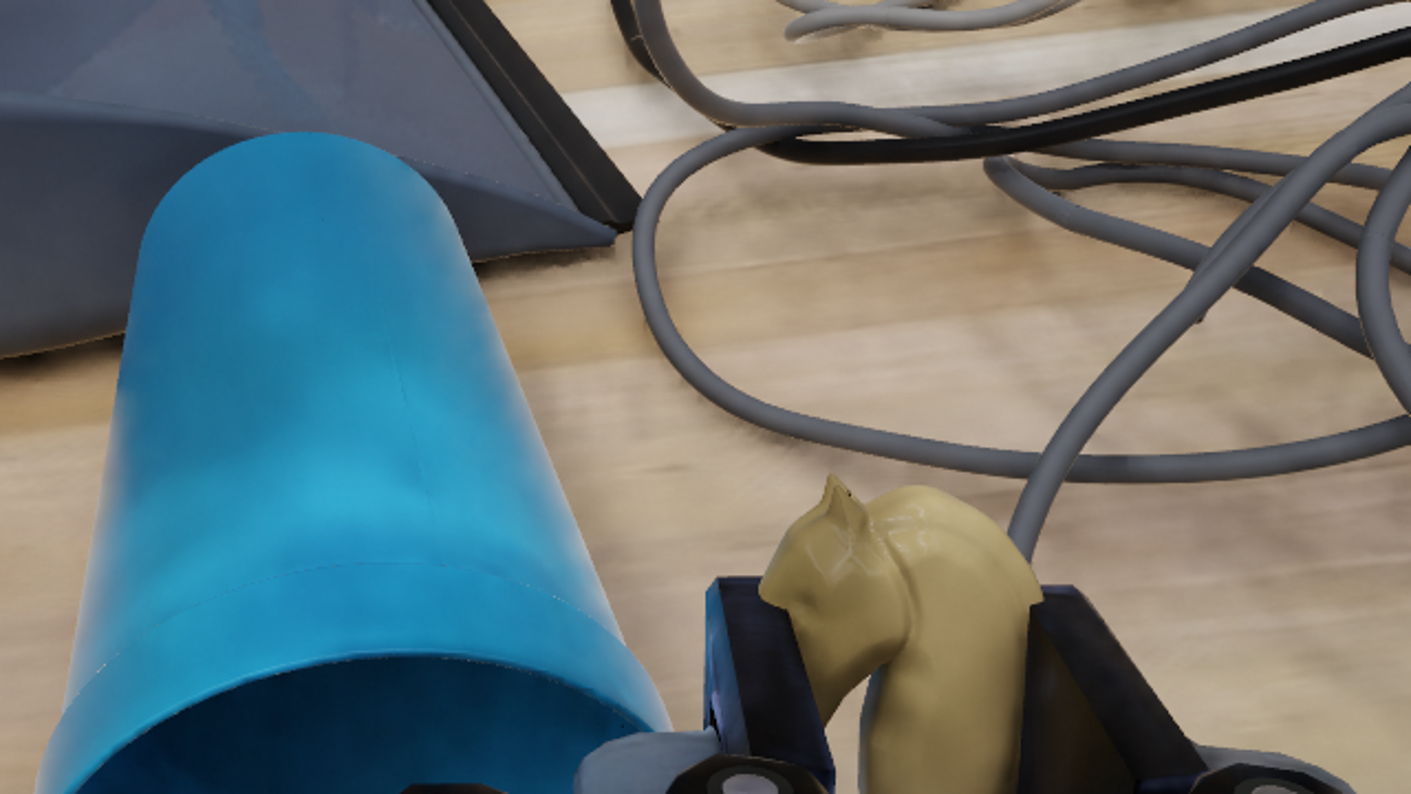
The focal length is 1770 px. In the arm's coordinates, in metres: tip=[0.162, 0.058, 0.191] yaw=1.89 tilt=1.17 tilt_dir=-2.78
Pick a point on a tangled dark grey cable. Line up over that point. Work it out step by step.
Tangled dark grey cable: at (1392, 195)
Spot straight below the gripper: below the picture
Offset right in the picture ~ 0.100 m
Offset up in the picture ~ 0.129 m
Picture right, in the arm's axes = (cos(yaw), sin(yaw)) = (cos(1.89), sin(1.89)) = (-0.314, 0.949)
Picture up, in the arm's axes = (-sin(yaw), cos(yaw)) = (-0.949, -0.314)
Move = offset right * picture right + offset up * picture up = 0.100 * (-0.314, 0.949) + 0.129 * (-0.949, -0.314) = (-0.154, 0.054) m
New position = tip + move = (0.162, 0.058) + (-0.154, 0.054) = (0.008, 0.112) m
Length of the move = sqrt((-0.154)**2 + 0.054**2) = 0.163 m
Lined up to begin with (within 0.02 m)? 0.163 >= 0.02, so no
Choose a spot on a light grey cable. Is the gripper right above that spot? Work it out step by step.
Light grey cable: at (1028, 12)
Spot straight below the gripper: below the picture
Offset right in the picture ~ 0.067 m
Offset up in the picture ~ 0.251 m
Picture right, in the arm's axes = (cos(yaw), sin(yaw)) = (cos(1.89), sin(1.89)) = (-0.314, 0.949)
Picture up, in the arm's axes = (-sin(yaw), cos(yaw)) = (-0.949, -0.314)
Move = offset right * picture right + offset up * picture up = 0.067 * (-0.314, 0.949) + 0.251 * (-0.949, -0.314) = (-0.259, -0.015) m
New position = tip + move = (0.162, 0.058) + (-0.259, -0.015) = (-0.097, 0.043) m
Length of the move = sqrt((-0.259)**2 + (-0.015)**2) = 0.259 m
Lined up (within 0.02 m)? 0.259 >= 0.02, so no
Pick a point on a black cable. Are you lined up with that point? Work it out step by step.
Black cable: at (1259, 82)
Spot straight below the gripper: below the picture
Offset right in the picture ~ 0.093 m
Offset up in the picture ~ 0.176 m
Picture right, in the arm's axes = (cos(yaw), sin(yaw)) = (cos(1.89), sin(1.89)) = (-0.314, 0.949)
Picture up, in the arm's axes = (-sin(yaw), cos(yaw)) = (-0.949, -0.314)
Move = offset right * picture right + offset up * picture up = 0.093 * (-0.314, 0.949) + 0.176 * (-0.949, -0.314) = (-0.196, 0.033) m
New position = tip + move = (0.162, 0.058) + (-0.196, 0.033) = (-0.034, 0.091) m
Length of the move = sqrt((-0.196)**2 + 0.033**2) = 0.199 m
Lined up (within 0.02 m)? 0.199 >= 0.02, so no
